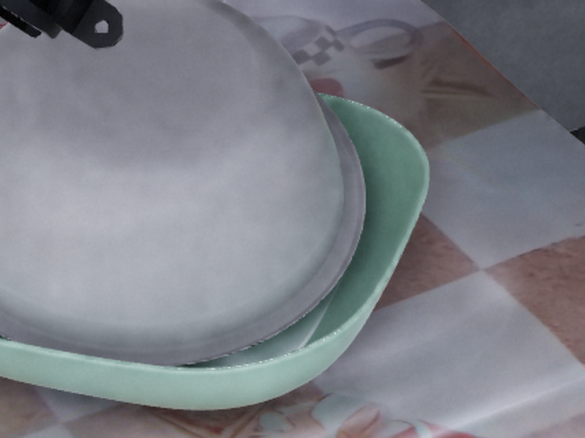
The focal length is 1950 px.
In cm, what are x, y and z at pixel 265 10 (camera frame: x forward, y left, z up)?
(69.6, 1.0, 7.4)

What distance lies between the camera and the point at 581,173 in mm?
614

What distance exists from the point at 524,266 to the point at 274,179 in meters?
0.088

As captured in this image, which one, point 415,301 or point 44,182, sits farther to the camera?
point 415,301

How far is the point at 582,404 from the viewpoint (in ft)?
1.724

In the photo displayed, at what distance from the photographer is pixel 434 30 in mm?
681

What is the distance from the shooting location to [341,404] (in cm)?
52.6

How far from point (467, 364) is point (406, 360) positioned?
17 mm

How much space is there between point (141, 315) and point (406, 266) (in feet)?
0.301

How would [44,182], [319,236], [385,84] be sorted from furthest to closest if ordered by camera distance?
[385,84] > [319,236] > [44,182]

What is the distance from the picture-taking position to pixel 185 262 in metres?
0.521

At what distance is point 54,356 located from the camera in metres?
0.500

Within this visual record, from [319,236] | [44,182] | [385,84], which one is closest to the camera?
[44,182]

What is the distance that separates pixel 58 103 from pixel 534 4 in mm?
423

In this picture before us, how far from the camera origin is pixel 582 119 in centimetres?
96.5

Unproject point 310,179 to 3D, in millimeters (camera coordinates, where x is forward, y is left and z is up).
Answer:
(543, -5, 11)

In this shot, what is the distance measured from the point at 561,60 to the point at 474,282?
0.384 metres

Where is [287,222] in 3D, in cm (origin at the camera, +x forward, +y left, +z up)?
(53.6, 0.2, -0.1)

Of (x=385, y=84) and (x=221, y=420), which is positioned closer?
(x=221, y=420)

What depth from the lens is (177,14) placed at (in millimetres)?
555

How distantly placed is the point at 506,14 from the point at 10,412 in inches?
17.15

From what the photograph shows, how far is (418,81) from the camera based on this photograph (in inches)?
25.83
